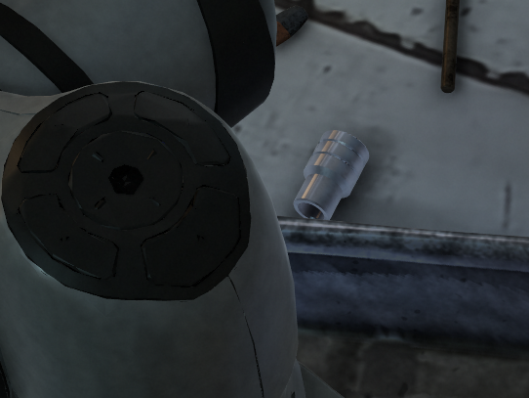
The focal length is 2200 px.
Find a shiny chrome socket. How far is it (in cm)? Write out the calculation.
Location: (339, 155)
Endpoints: (306, 164), (352, 189)
Apparent span = √((352 - 306)² + (189 - 164)²) = 52 px
Actual span ≈ 2.6 cm
Depth = focal length × actual span / apparent span = 2200 × 2.6 / 52 = 110.0 cm
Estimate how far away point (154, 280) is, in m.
0.60
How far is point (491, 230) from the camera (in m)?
1.09
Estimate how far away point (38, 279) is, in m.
0.60
